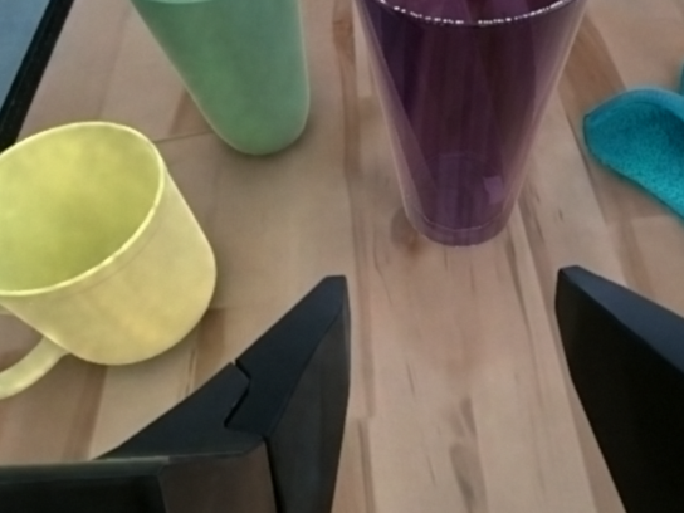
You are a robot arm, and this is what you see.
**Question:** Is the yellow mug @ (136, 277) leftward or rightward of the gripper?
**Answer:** left

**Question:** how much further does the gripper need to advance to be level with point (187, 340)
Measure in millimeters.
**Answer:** 148

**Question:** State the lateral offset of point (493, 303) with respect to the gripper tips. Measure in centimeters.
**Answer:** right by 4.0

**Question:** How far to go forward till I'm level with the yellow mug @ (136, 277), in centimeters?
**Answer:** 10.6

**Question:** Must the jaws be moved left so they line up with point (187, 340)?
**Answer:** Yes.

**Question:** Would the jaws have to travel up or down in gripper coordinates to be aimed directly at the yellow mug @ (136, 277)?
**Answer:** down

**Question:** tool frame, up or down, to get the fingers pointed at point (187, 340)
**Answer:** down

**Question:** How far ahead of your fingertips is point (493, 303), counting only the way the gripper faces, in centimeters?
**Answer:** 15.5

